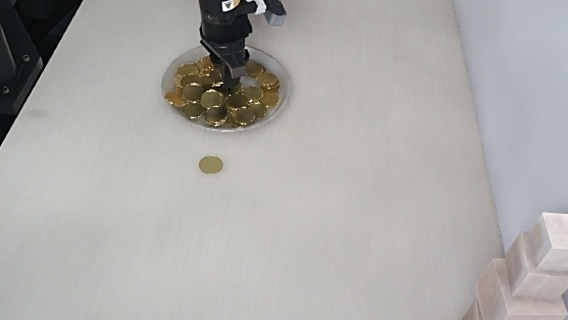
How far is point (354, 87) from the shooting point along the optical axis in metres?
0.984

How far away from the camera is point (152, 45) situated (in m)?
1.011

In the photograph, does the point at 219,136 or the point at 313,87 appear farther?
the point at 313,87

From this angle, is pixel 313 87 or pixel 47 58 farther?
pixel 47 58

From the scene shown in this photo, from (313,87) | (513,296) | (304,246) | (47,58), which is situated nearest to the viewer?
(513,296)

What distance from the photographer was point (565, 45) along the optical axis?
0.664 m

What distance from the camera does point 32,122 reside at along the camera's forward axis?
0.884 meters

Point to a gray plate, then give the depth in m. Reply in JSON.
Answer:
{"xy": [285, 84], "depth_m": 0.958}

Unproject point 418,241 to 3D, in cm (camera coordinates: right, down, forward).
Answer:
(18.4, 11.0, 79.9)

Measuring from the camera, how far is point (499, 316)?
60.2 cm

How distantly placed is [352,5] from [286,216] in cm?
51.2

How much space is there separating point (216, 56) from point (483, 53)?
1.445 ft

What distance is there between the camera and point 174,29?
1.043 m

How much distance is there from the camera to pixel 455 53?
3.485ft

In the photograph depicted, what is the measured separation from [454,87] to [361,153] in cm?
24.0

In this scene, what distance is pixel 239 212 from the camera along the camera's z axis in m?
0.809

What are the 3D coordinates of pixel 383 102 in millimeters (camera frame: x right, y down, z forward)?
(166, -96, 966)

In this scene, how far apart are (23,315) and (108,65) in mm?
424
